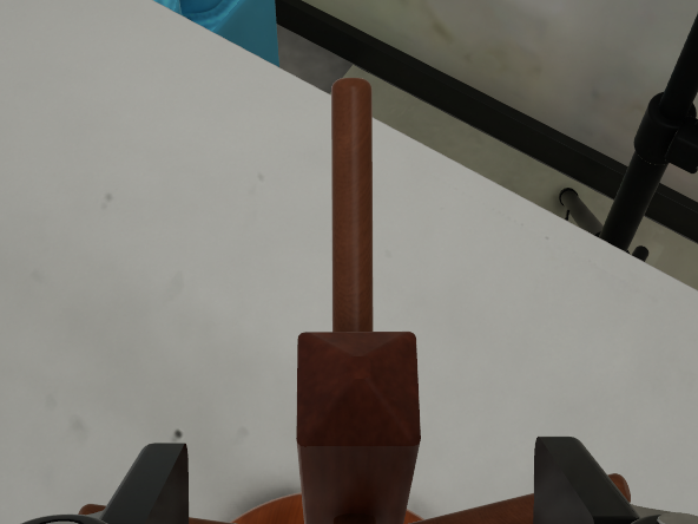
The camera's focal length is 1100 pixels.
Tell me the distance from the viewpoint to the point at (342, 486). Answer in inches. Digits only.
8.2
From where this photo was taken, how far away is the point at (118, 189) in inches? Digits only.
22.9
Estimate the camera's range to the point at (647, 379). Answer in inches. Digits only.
21.1
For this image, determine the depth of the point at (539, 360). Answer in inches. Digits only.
21.2
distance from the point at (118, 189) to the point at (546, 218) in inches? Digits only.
8.9
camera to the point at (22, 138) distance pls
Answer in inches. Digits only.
23.4
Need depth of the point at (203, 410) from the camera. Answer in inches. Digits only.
20.7
